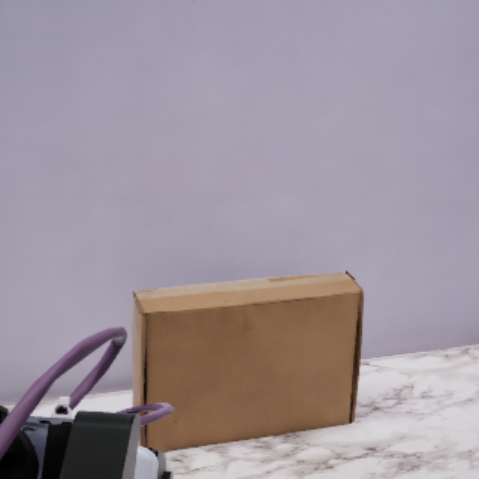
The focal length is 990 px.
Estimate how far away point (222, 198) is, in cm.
123.8
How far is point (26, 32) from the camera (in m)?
1.075
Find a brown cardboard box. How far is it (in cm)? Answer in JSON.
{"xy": [222, 361], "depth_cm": 114.1}
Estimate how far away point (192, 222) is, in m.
1.235
